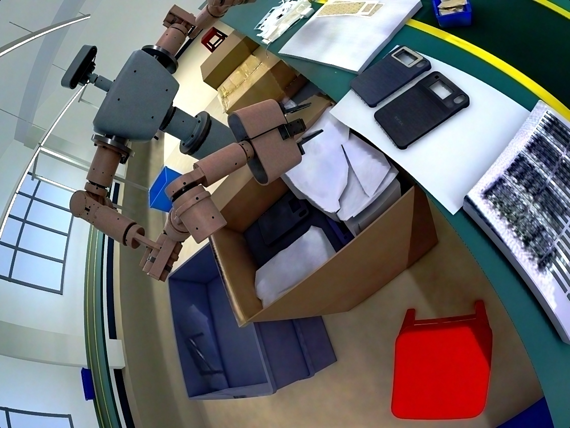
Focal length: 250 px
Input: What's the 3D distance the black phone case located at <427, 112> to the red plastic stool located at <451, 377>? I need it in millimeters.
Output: They're about 667 mm apart.
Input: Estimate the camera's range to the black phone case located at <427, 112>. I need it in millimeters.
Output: The depth is 421 mm.
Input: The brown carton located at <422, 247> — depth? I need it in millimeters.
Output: Estimated at 861 mm.
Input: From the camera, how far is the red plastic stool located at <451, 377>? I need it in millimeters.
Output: Maybe 446 mm.
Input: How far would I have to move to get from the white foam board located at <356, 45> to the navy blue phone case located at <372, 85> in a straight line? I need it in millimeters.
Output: Around 196 mm.
